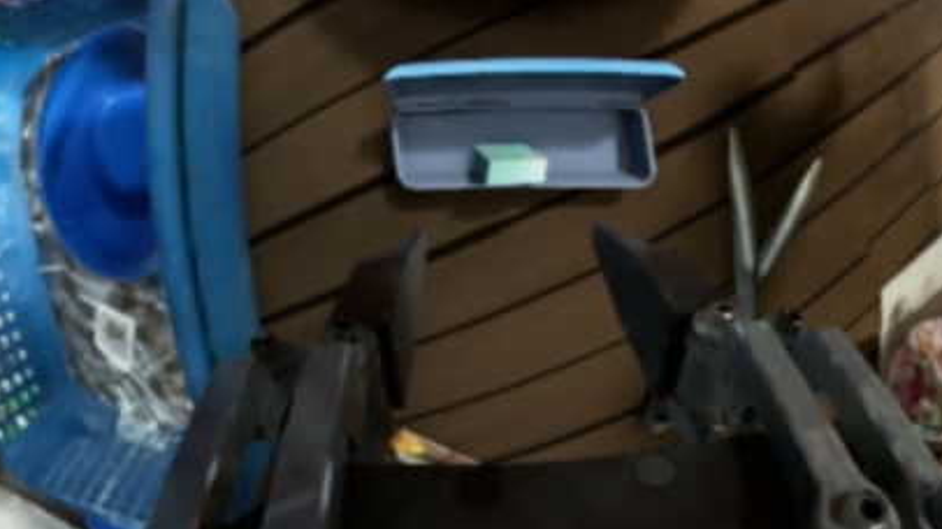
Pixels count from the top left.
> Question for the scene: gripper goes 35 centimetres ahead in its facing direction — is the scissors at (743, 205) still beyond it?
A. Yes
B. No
B.
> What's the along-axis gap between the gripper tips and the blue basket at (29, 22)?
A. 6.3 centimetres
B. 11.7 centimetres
B.
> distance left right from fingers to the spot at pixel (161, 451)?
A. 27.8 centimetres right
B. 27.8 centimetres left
B.
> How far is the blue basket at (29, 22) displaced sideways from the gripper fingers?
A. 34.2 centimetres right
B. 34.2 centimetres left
B.
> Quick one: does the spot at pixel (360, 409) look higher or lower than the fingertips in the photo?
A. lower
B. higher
A.
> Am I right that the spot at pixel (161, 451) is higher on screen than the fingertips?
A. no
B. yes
A.
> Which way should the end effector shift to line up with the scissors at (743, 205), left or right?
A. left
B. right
B.
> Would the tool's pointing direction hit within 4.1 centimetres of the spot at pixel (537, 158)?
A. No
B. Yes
B.
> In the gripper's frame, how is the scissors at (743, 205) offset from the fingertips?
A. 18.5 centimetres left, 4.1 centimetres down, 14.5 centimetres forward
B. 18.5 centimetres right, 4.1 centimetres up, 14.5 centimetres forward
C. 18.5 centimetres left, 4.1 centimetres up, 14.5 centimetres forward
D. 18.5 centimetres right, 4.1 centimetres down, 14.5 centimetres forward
D.
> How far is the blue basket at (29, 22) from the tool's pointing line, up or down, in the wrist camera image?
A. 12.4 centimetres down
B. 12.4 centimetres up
B.
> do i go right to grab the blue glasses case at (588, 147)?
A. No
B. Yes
B.
